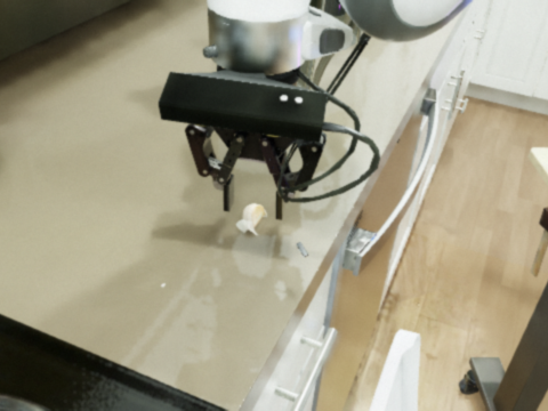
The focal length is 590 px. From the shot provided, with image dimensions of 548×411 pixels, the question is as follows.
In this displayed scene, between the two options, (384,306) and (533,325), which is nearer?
(533,325)

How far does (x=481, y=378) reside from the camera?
152.0 centimetres

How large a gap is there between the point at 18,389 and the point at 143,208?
24.9 cm

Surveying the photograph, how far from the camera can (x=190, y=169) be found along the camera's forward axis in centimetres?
74.0

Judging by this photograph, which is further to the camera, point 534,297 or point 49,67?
point 534,297

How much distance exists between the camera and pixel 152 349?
0.51 meters

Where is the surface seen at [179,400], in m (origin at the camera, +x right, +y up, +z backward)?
(-0.074, -0.153, -0.471)

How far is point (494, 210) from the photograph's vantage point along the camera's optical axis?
2281mm

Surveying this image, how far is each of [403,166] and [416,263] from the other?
90.2 centimetres

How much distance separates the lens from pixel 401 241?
180.3 centimetres

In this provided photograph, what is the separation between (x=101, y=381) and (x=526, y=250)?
1.92 meters

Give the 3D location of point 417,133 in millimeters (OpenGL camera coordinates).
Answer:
(303, 153, -1249)

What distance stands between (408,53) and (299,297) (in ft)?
2.21

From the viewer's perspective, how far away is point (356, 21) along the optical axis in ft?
1.43

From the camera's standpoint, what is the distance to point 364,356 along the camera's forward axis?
5.493ft

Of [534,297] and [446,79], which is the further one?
[534,297]

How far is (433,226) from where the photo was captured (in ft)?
7.14
